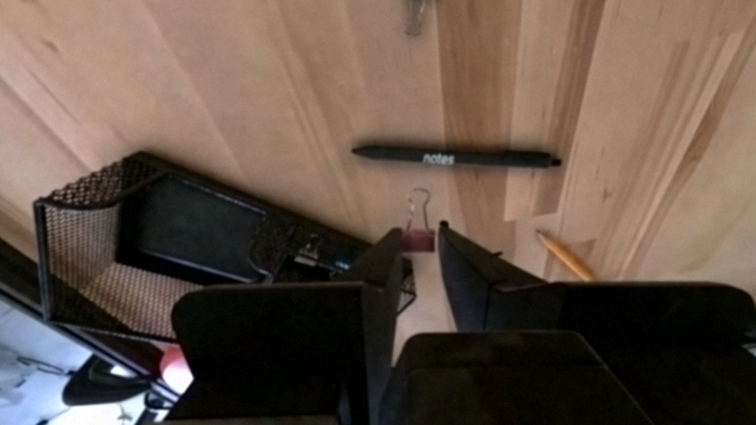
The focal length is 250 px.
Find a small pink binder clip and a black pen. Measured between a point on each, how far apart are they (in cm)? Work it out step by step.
Small pink binder clip: pixel (427, 241), depth ≈ 10.8 cm
Black pen: pixel (478, 159), depth ≈ 16.1 cm
Offset in the image plane ≈ 5.8 cm
Depth offset = 16.1 - 10.8 = 5.3 cm
Total distance = √(offset in the image plane² + depth offset²) = √(5.8² + 5.3²) = 7.9 cm
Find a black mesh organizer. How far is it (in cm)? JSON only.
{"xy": [256, 238], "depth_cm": 14.8}
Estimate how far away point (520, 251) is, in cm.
22.7
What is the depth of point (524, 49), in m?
0.14
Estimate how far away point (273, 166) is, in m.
0.16
